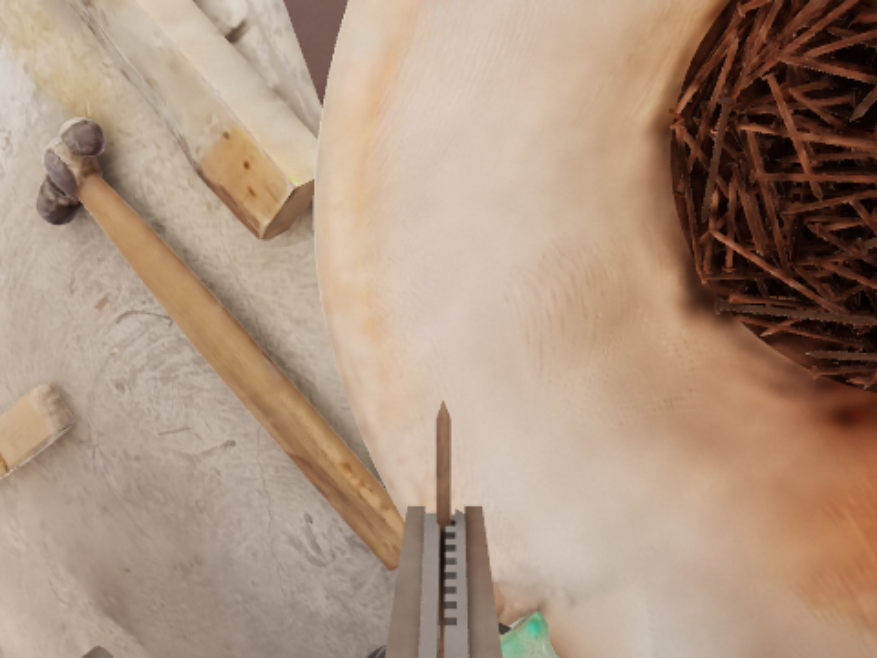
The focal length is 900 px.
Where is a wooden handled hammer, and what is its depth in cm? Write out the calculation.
Pixel: (158, 271)
Opposite edges: (49, 144), (362, 542)
Span in pixels = sqrt((362 - 49)^2 + (542 - 144)^2) = 506 px
Physical span ≈ 30.3 cm
Distance = focal length * physical span / span in pixels = 900 * 30.3 / 506 = 53.9 cm
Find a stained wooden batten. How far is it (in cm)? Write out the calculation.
Pixel: (240, 110)
Opposite edges: (166, 124), (242, 56)
Span in pixels = sqrt((242 - 166)^2 + (124 - 56)^2) = 102 px
Physical span ≈ 5.4 cm
Distance = focal length * physical span / span in pixels = 900 * 5.4 / 102 = 47.6 cm
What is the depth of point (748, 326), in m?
0.365
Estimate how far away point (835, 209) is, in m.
0.329
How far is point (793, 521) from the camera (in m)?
0.308
